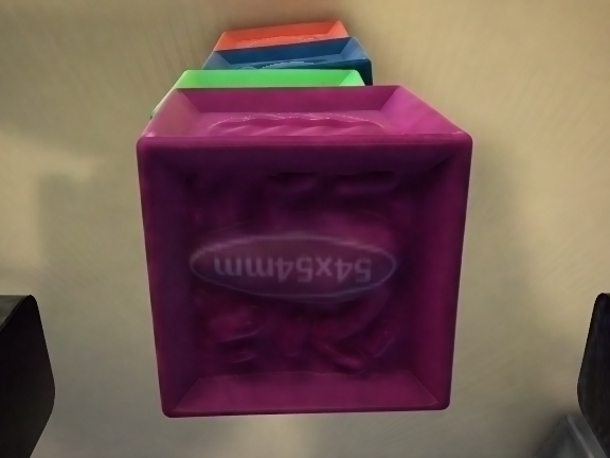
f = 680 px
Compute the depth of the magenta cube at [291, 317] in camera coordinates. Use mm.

124 mm.

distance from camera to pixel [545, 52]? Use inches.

12.6 in.

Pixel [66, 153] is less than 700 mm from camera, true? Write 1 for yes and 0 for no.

1

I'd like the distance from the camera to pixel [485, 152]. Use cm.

33.8 cm.

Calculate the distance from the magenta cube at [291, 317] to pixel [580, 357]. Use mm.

316 mm.

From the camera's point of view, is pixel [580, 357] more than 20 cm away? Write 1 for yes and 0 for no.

1

